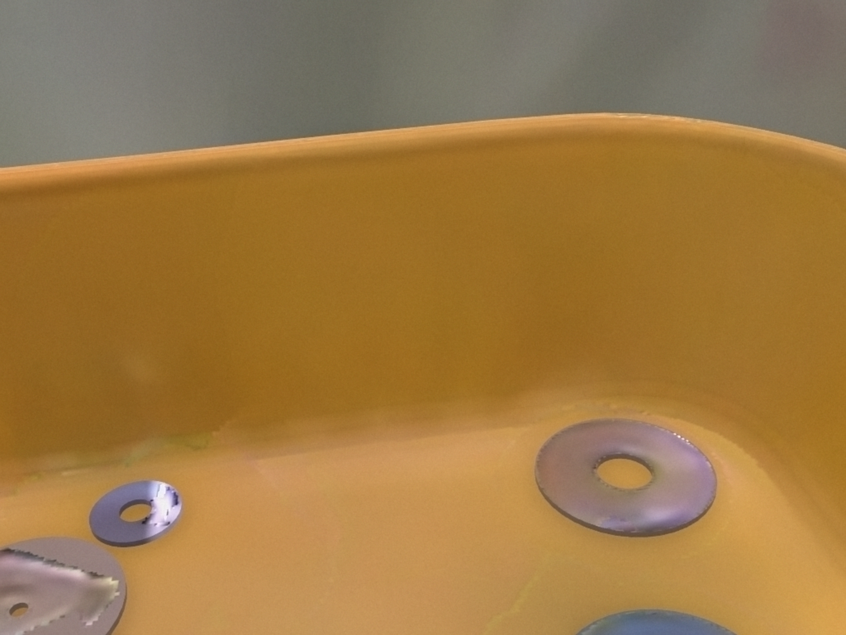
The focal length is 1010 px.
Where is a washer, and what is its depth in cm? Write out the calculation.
Position in the image: (663, 506)
Endpoints: (534, 464), (716, 490)
Size in the image = sqrt((716 - 534)^2 + (490 - 464)^2) = 184 px
Actual size ≈ 3.3 cm
Depth = focal length * actual size / size in the image = 1010 * 3.3 / 184 = 18.1 cm
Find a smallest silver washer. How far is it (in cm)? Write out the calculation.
Position in the image: (136, 533)
Endpoints: (90, 525), (181, 502)
Size in the image = sqrt((181 - 90)^2 + (525 - 502)^2) = 94 px
Actual size ≈ 1.6 cm
Depth = focal length * actual size / size in the image = 1010 * 1.6 / 94 = 17.2 cm
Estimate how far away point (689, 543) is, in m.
0.175
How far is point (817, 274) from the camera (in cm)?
17.7
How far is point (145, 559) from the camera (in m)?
0.176
